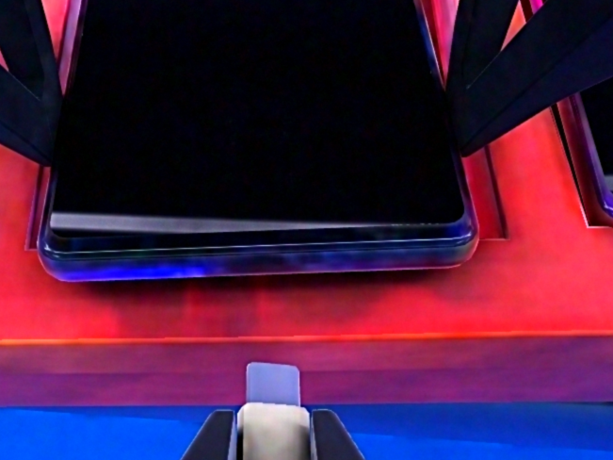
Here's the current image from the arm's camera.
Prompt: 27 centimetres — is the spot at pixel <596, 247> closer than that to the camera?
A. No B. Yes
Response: B

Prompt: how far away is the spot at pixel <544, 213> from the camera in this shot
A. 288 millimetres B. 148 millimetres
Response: B

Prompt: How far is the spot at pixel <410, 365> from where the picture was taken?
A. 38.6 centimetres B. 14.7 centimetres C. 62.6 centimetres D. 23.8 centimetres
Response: B

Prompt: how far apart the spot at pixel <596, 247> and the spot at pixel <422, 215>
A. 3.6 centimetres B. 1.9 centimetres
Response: A

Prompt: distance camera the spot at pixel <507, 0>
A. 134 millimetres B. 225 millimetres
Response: A

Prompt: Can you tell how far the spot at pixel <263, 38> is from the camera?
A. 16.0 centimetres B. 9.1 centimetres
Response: A

